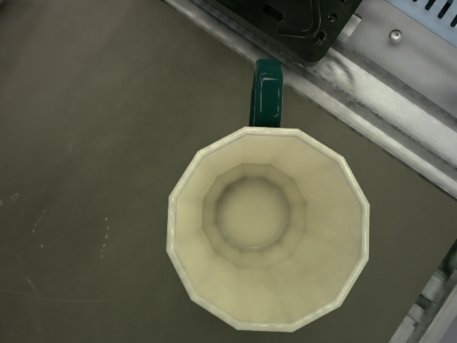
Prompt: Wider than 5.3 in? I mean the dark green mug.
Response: No

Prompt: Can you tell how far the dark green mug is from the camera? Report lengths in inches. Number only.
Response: 9.3

